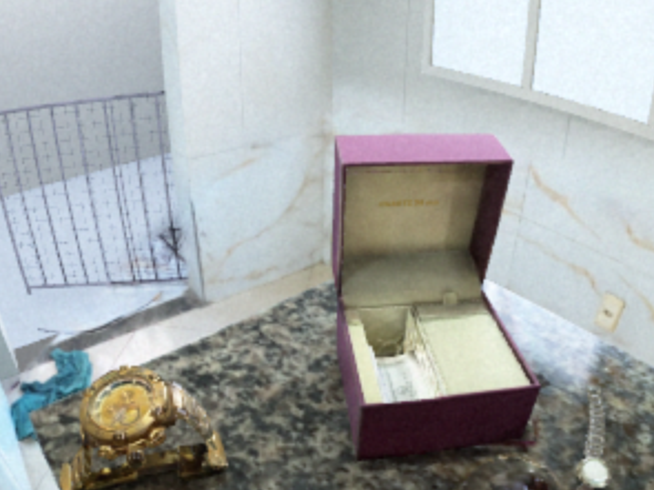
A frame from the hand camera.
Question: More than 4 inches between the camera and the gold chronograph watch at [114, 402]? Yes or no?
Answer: yes

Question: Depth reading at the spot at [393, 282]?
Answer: 14.6 inches

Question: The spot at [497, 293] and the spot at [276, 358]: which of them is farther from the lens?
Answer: the spot at [497, 293]

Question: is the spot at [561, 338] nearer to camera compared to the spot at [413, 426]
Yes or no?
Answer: no

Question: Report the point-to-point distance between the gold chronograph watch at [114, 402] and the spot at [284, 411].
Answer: 4.8 inches

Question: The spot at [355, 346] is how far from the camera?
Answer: 12.8 inches

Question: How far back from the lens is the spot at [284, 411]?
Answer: 13.2 inches

